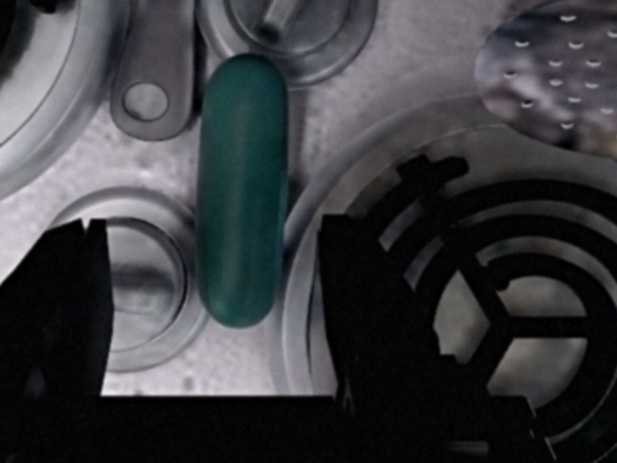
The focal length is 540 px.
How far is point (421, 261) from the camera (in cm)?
15.9
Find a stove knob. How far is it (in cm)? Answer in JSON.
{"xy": [275, 14], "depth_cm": 14.4}
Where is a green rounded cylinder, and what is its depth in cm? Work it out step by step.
Pixel: (246, 239)
Edge pixels: (237, 329), (245, 53)
Apparent size = sqrt((245 - 237)^2 + (329 - 53)^2) = 276 px
True size: about 7.2 cm
Distance from the camera = focal length * true size / apparent size = 540 * 7.2 / 276 = 14.1 cm
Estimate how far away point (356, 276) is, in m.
0.096
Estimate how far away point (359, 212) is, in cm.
15.8
